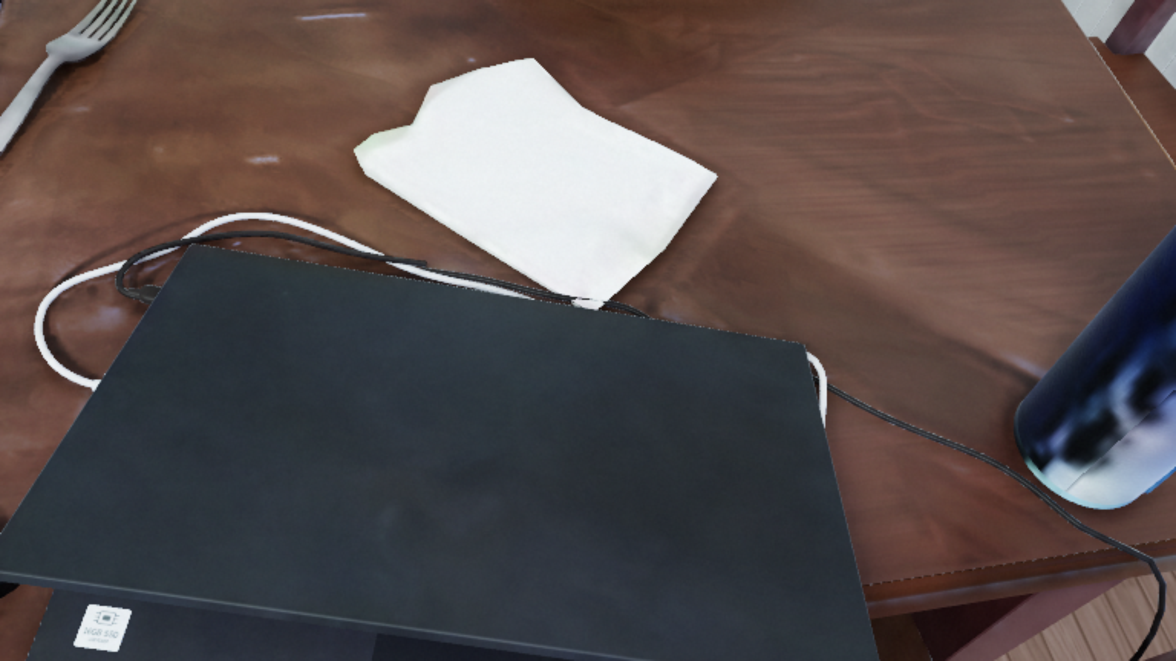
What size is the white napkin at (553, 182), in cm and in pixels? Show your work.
Actual size ≈ 17.5 cm
Endpoints: (424, 100), (661, 251)
Size in the image = √((661 - 424)² + (251 - 100)²) = 281 px
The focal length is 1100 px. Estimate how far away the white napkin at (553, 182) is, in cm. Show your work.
Depth = focal length · actual size / size in the image = 1100 · 17.5 / 281 = 68.5 cm
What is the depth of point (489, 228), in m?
0.619
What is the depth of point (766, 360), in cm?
57.0
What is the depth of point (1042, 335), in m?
0.647
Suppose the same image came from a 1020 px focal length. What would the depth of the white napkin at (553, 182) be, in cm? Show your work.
Depth = focal length · actual size / size in the image = 1020 · 17.5 / 281 = 63.5 cm
